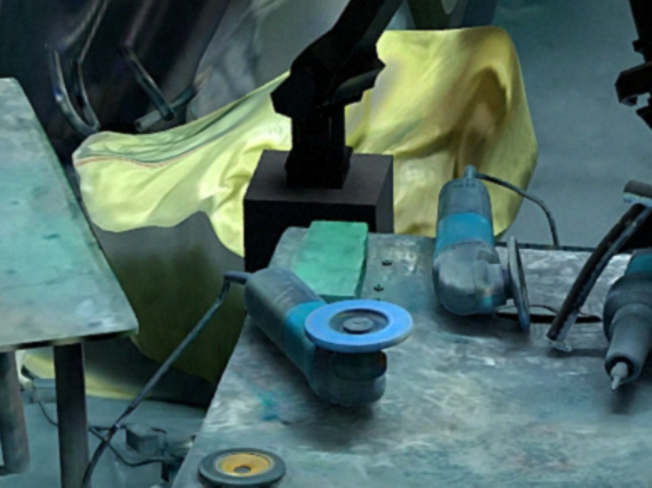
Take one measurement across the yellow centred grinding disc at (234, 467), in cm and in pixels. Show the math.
True span ≈ 7.9 cm
Edge pixels: (197, 467), (286, 467)
Span in the image = 286 - 197 = 89 px
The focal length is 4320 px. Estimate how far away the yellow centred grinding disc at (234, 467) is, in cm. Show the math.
Depth = focal length * true span / span in the image = 4320 * 7.9 / 89 = 383.5 cm
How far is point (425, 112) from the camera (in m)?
4.774
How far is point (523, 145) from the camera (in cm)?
479.5
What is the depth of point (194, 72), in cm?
522.8
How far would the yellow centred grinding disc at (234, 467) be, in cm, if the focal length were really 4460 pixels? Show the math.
Depth = focal length * true span / span in the image = 4460 * 7.9 / 89 = 395.9 cm
